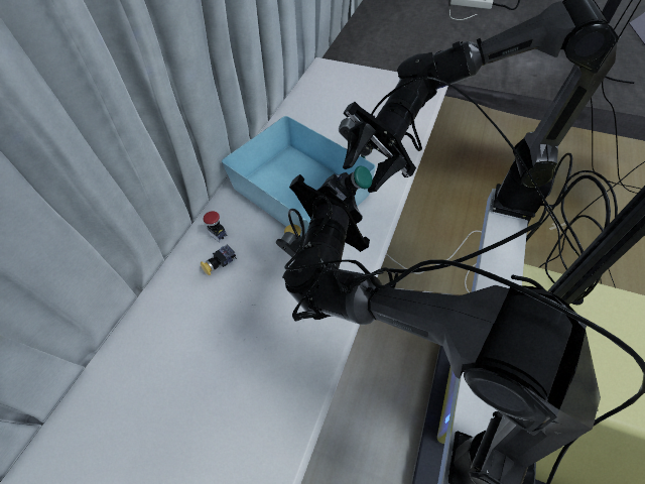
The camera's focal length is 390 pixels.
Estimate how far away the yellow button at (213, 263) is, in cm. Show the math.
Real size ≈ 8.0 cm
Endpoints: (203, 271), (233, 250)
Size in the image = √((233 − 203)² + (271 − 250)²) = 37 px
Depth = focal length × real size / size in the image = 390 × 8.0 / 37 = 84.3 cm
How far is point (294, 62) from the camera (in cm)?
123.4
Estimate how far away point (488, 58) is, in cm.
63.7
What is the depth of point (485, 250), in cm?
36.1
